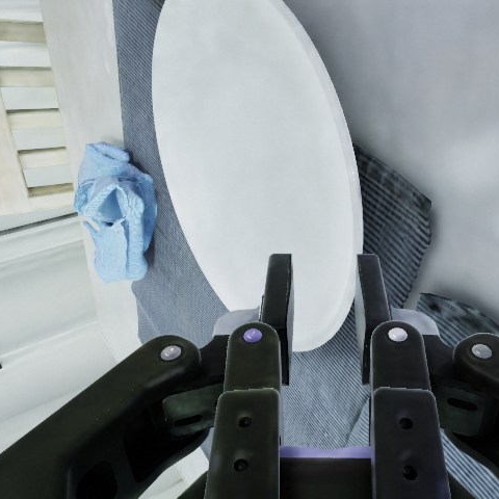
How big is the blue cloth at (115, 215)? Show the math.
Real size ≈ 12.3 cm
Edge pixels: (108, 143), (123, 279)
Apparent size = sqrt((123 - 108)^2 + (279 - 143)^2) = 137 px
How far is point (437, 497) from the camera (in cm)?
8.1
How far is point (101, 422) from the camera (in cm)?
10.1
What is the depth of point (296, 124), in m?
0.241
